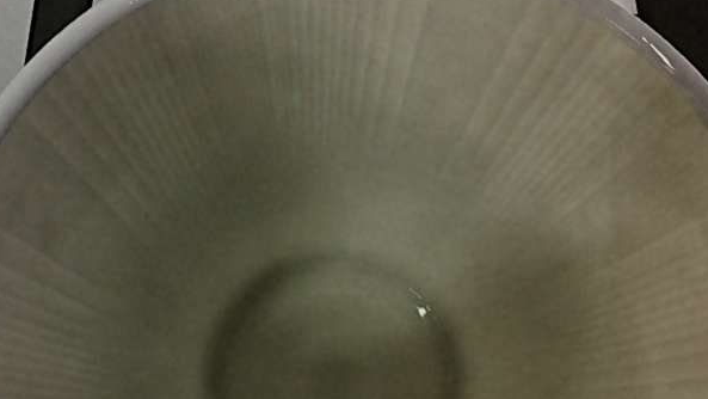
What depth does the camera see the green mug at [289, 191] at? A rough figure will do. 13 centimeters.
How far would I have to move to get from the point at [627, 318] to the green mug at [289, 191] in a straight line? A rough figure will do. 7 centimeters.
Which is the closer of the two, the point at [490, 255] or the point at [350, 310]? The point at [490, 255].
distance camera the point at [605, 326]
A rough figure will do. 9 centimeters.
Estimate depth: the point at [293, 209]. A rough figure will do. 13 centimeters.
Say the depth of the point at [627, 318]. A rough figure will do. 9 centimeters.
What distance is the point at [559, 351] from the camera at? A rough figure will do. 11 centimeters.
